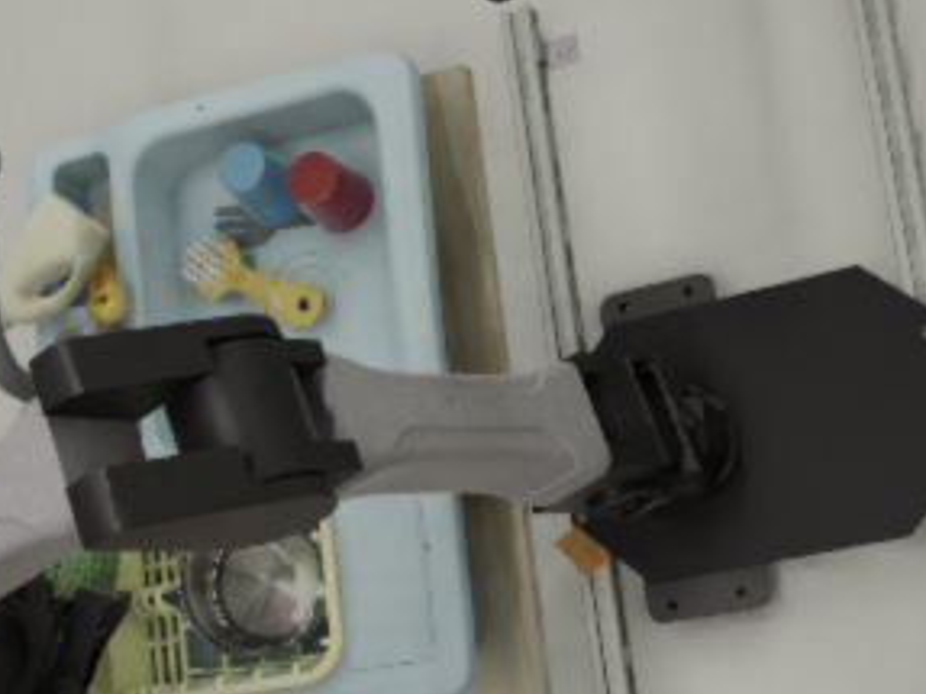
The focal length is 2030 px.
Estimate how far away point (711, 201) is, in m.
1.21
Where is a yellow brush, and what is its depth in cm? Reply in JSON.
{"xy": [227, 266], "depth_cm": 129.7}
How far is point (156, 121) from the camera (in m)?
1.29
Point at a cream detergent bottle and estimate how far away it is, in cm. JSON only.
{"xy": [53, 240], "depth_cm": 128.3}
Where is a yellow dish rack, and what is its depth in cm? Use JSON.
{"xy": [133, 676], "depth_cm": 126.6}
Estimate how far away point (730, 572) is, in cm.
115.9
